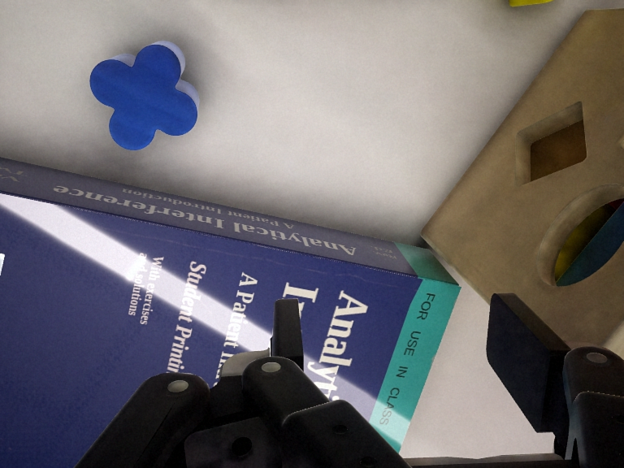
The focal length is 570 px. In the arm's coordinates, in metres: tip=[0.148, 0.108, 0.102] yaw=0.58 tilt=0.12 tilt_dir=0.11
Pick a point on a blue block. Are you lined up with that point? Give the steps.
Blue block: at (157, 105)
Spot straight below the gripper: (315, 194)
Gap right in the image: about -0.071 m
Gap up in the image: about 0.051 m
Image right, in the arm's axes = (cos(yaw), sin(yaw)) = (cos(0.58), sin(0.58)) = (0.836, 0.548)
Image up, in the arm's axes = (-sin(yaw), cos(yaw)) = (-0.548, 0.836)
Move = gap right * image right + gap up * image up = -0.071 * (0.836, 0.548) + 0.051 * (-0.548, 0.836) = (-0.087, 0.004) m
Target = tip + move = (0.148, 0.108) + (-0.087, 0.004) = (0.061, 0.112) m
Distance to move = sqrt((-0.087)^2 + 0.004^2) = 0.087 m
Lined up (within 0.02 m)? 0.087 >= 0.02, so no
